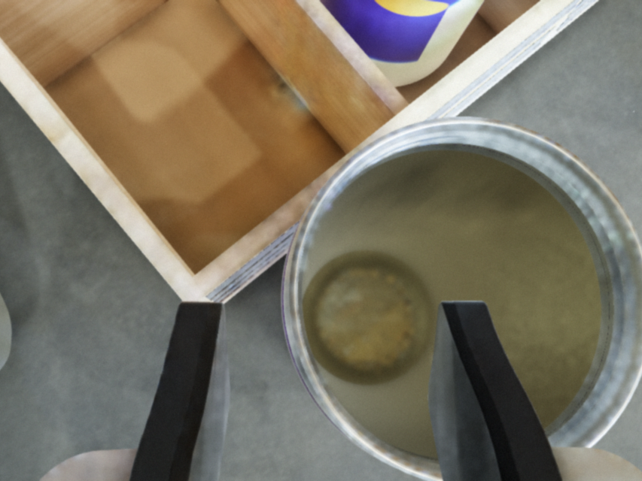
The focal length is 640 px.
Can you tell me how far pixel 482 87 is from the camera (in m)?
0.275

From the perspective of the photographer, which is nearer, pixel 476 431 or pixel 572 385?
pixel 476 431

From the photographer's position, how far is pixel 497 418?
77 mm

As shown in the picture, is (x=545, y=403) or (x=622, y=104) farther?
(x=622, y=104)

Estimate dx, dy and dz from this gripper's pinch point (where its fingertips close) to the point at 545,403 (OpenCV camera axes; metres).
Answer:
(0.056, 0.025, 0.061)

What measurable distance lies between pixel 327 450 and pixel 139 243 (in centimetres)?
14.1

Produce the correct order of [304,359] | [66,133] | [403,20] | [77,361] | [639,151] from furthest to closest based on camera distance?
[639,151] → [77,361] → [403,20] → [66,133] → [304,359]

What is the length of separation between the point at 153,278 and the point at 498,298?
0.156 meters

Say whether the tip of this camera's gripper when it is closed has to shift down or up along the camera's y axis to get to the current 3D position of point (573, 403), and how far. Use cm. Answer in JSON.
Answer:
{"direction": "down", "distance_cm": 2.3}

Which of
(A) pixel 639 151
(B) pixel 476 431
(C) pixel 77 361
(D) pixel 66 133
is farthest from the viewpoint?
(A) pixel 639 151

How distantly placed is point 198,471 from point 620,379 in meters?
0.108

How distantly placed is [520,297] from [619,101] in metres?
0.178

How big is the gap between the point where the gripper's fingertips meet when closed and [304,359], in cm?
3.2

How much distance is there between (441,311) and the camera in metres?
0.097

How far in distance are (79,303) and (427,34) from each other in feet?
0.626

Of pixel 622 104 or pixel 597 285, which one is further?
pixel 622 104

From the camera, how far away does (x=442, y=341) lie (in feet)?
0.316

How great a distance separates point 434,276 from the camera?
10.51 inches

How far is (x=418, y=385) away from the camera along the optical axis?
0.815 ft

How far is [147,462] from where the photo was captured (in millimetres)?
70

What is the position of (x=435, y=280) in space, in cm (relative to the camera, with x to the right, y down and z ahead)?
(4.8, 1.7, 26.8)

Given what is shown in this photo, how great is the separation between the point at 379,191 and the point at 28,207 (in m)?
0.183

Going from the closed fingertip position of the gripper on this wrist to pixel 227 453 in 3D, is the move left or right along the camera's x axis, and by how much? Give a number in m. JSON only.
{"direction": "left", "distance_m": 0.043}

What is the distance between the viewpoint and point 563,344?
0.570 ft

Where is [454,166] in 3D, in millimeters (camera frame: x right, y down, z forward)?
(36, -20, 174)

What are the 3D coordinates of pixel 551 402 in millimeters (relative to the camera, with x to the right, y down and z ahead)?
(58, 41, 163)

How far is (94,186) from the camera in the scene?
7.77 inches
